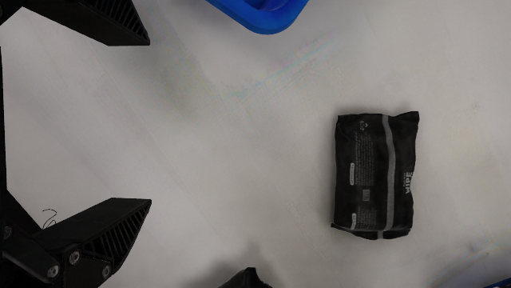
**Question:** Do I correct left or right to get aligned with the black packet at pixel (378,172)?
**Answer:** Looks like right.

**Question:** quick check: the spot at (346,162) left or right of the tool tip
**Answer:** Going by the photo, right.

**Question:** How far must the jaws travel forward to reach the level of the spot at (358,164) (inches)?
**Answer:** Approximately 4.4 in.

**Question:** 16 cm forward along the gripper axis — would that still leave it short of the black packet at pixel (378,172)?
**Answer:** nope

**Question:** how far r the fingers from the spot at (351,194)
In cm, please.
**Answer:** 21.3 cm.

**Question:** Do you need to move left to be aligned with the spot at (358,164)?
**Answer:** nope

